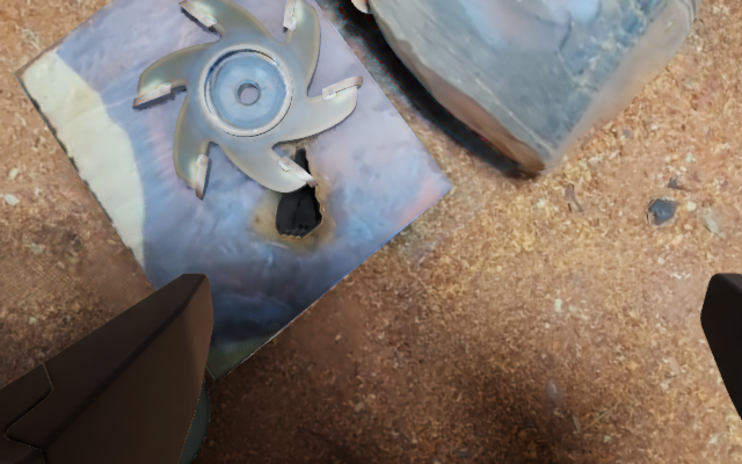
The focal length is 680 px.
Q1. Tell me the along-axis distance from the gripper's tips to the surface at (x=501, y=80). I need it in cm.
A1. About 22.4cm, forward only.

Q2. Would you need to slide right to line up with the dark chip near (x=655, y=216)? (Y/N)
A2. Y.

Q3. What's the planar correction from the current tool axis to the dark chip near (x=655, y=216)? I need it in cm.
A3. Move the gripper 17.7cm right and 13.7cm down.

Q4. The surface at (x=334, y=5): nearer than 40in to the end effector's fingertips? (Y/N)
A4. Y.

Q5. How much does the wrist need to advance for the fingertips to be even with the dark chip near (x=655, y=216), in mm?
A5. Something like 313mm.

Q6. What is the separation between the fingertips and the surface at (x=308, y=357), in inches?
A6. Roughly 14.4in.

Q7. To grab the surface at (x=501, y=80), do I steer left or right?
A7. It's right for the surface at (x=501, y=80).

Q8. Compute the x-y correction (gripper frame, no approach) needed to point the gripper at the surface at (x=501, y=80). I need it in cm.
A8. Go 4.8cm right and 2.1cm down.

